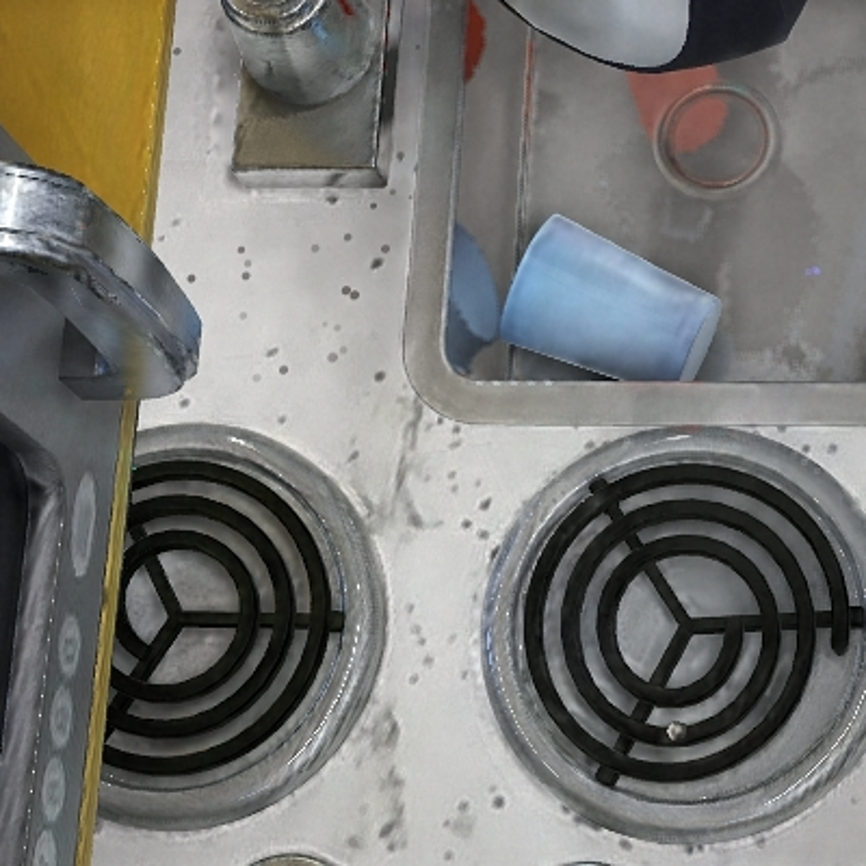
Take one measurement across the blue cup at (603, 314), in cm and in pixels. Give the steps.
Physical size ≈ 7.2 cm
Edge pixels: (517, 271), (701, 363)
Size in pixels = √((701 − 517)² + (363 − 271)²) = 206 px
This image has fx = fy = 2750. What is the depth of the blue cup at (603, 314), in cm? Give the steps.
Distance from the camera = focal length × physical size ÷ size in pixels = 2750 × 7.2 ÷ 206 = 96.1 cm
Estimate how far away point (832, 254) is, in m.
0.977
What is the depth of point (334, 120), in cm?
92.7
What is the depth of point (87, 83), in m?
0.688
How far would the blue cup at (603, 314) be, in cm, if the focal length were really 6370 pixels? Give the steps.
Distance from the camera = focal length × physical size ÷ size in pixels = 6370 × 7.2 ÷ 206 = 222.6 cm
